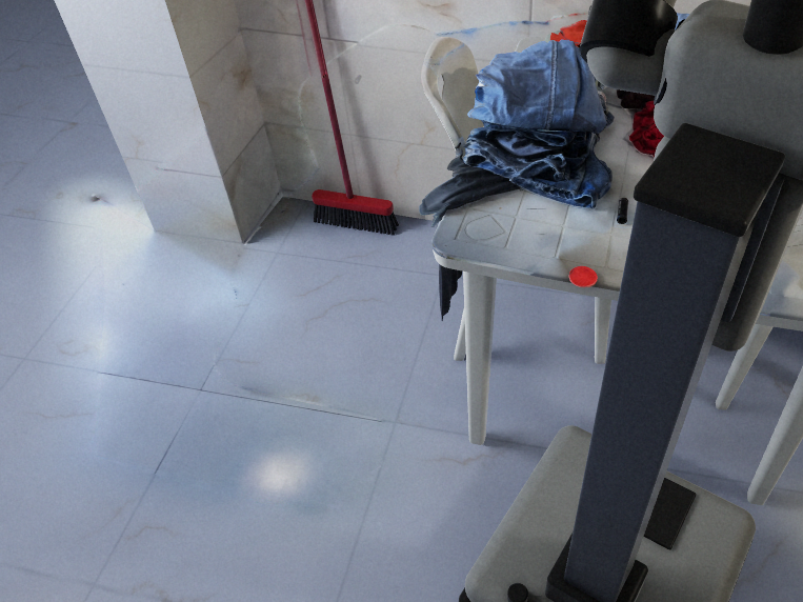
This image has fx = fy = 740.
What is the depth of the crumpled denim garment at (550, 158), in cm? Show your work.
Actual span ~ 31.3 cm
Opposite edges: (470, 132), (612, 179)
Span in pixels = sqrt((612 - 470)**2 + (179 - 132)**2) = 150 px
Depth = focal length * actual span / span in pixels = 740 * 31.3 / 150 = 154.4 cm
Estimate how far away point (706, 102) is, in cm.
76.8
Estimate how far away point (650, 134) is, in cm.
157.1
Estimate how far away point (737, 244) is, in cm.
69.4
